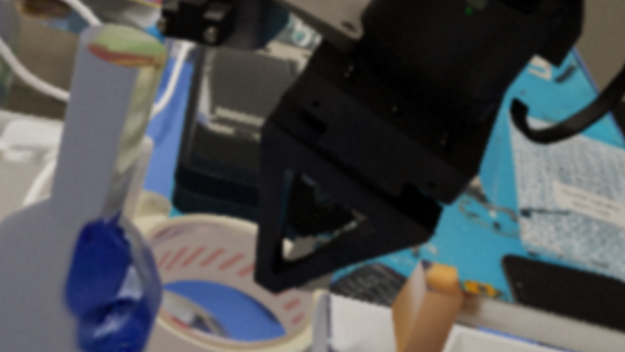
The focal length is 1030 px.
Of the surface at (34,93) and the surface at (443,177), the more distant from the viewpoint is the surface at (34,93).
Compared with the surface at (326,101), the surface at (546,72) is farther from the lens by 49.5 cm.
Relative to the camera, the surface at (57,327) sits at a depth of 29.2 cm.
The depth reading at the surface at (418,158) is 32.6 cm.
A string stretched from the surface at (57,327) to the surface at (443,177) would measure 12.7 cm.
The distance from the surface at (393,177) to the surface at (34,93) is 26.4 cm.
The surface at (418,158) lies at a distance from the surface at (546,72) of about 52.4 cm.
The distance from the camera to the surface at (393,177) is 33.1 cm.
